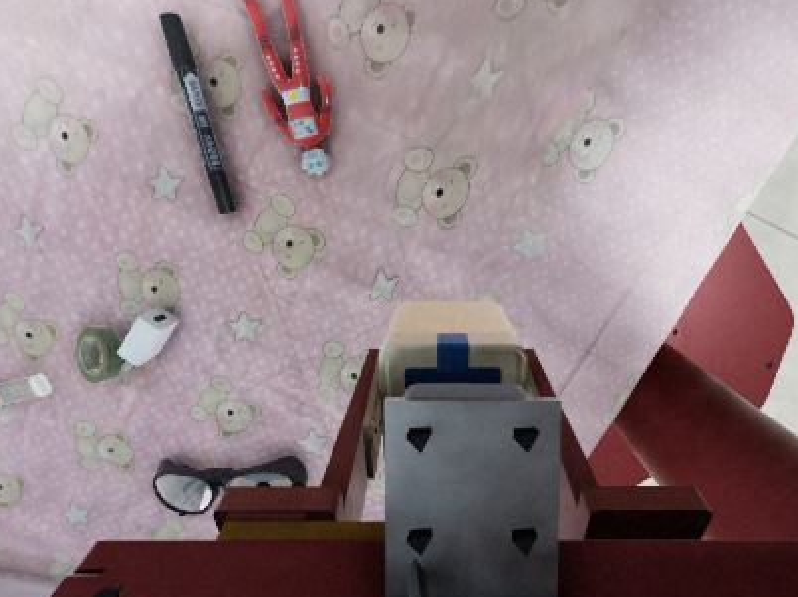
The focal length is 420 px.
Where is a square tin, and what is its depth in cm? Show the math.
Location: (417, 314)
Edge pixels: (391, 320), (507, 318)
Apparent span = sqrt((507 - 391)^2 + (320 - 318)^2) = 116 px
Actual span ≈ 4.4 cm
Depth = focal length * actual span / apparent span = 420 * 4.4 / 116 = 15.9 cm
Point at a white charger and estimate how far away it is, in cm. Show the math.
Location: (143, 336)
Edge pixels: (125, 369), (164, 310)
Apparent span = sqrt((164 - 125)^2 + (369 - 310)^2) = 71 px
Actual span ≈ 6.2 cm
Depth = focal length * actual span / apparent span = 420 * 6.2 / 71 = 36.7 cm
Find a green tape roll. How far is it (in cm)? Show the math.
Location: (92, 369)
Edge pixels: (95, 327), (102, 382)
Apparent span = sqrt((102 - 95)^2 + (382 - 327)^2) = 55 px
Actual span ≈ 4.7 cm
Depth = focal length * actual span / apparent span = 420 * 4.7 / 55 = 35.9 cm
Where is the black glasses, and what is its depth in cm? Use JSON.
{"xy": [179, 496], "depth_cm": 40.4}
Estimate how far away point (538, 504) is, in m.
0.066
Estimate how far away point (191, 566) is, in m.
0.075
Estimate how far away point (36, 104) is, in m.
0.326
